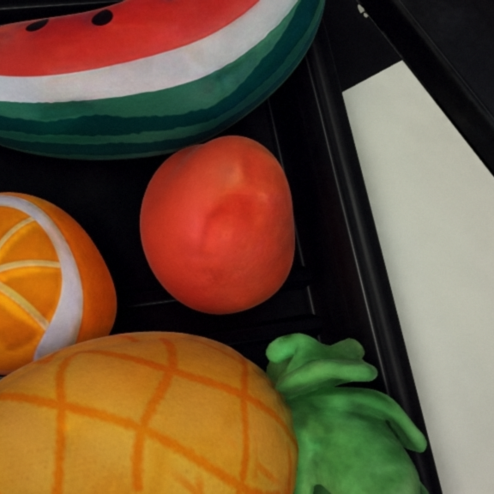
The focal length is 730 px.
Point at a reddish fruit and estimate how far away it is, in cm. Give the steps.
Location: (234, 225)
Edges: (198, 145), (239, 311)
Span in pixels = √((239 - 198)² + (311 - 145)²) = 171 px
Actual span ≈ 5.2 cm
Distance from the camera = focal length · actual span / span in pixels = 730 · 5.2 / 171 = 22.2 cm
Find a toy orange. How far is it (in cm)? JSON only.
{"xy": [5, 261], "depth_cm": 19.5}
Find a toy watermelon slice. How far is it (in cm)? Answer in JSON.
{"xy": [110, 80], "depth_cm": 21.4}
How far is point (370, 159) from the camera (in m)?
0.275
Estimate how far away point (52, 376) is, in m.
0.164
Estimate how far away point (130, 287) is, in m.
0.246
